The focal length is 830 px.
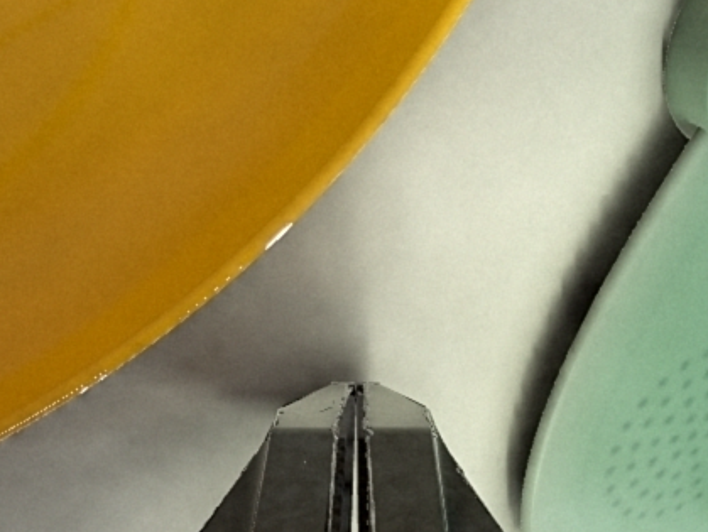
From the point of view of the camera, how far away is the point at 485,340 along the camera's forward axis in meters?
0.130

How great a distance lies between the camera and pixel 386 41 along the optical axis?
77mm

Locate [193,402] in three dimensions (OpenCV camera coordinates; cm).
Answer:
(-2.1, 1.8, 11.0)

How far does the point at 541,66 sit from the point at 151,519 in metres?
0.083

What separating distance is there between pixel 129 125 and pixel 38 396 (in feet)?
0.087

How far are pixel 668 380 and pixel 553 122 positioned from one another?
0.053 metres

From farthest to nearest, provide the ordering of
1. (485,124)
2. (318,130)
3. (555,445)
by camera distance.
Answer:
(555,445)
(485,124)
(318,130)

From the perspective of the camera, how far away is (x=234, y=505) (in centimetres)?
8.8

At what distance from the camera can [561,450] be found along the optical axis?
0.449 ft

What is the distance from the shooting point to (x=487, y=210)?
0.118 meters

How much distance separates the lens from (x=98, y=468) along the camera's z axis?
10.8cm

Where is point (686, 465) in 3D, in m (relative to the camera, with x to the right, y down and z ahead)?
(0.063, 0.038, 0.155)

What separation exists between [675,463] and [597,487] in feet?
0.060

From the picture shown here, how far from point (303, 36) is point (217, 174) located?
0.016 m

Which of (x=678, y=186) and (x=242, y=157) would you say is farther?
(x=678, y=186)

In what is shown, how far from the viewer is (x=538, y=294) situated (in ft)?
0.429

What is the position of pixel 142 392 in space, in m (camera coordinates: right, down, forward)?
(-0.027, 0.016, 0.106)

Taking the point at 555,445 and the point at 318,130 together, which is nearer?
the point at 318,130

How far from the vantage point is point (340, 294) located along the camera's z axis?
113 mm

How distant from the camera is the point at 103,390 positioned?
10.3cm

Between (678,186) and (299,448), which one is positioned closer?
(299,448)

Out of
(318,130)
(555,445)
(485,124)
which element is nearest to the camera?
(318,130)

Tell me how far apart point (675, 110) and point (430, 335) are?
0.049 metres
